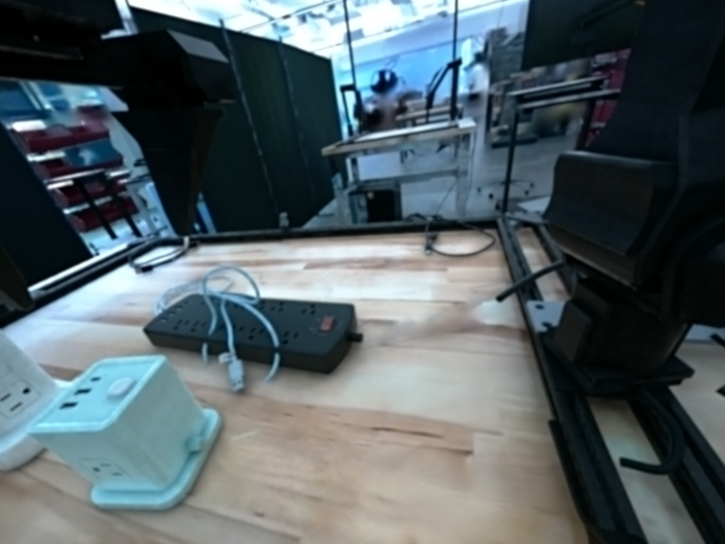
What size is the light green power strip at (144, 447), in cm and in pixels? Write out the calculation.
Actual size ≈ 11.9 cm
Endpoints: (79, 377), (187, 493)
Apparent size = √((187 - 79)² + (493 - 377)²) = 158 px
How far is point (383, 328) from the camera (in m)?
0.351
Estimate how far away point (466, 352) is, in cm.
29.8
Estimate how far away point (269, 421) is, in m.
0.267
